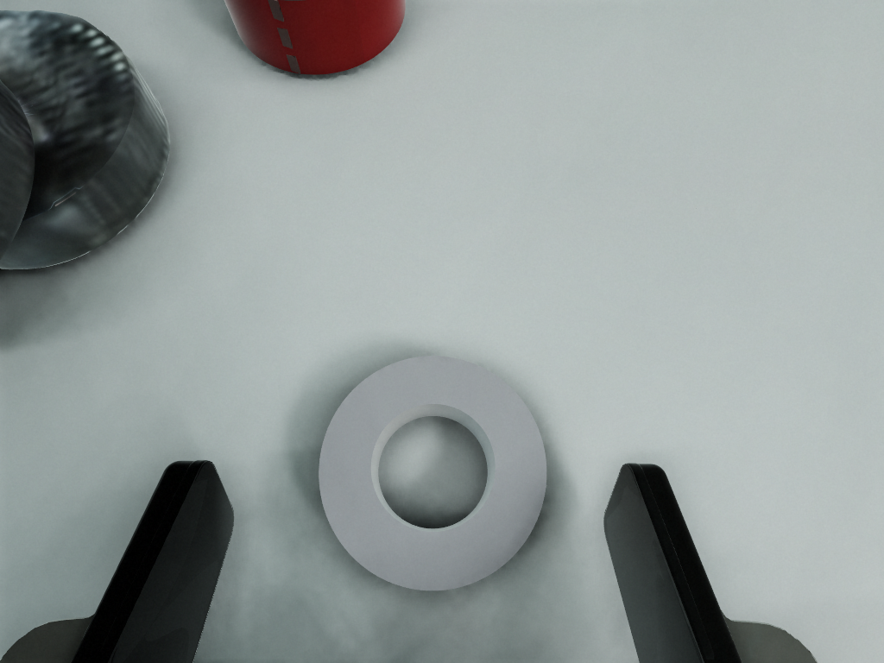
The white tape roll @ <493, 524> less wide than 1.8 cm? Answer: No
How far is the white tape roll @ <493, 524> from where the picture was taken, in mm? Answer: 104 mm
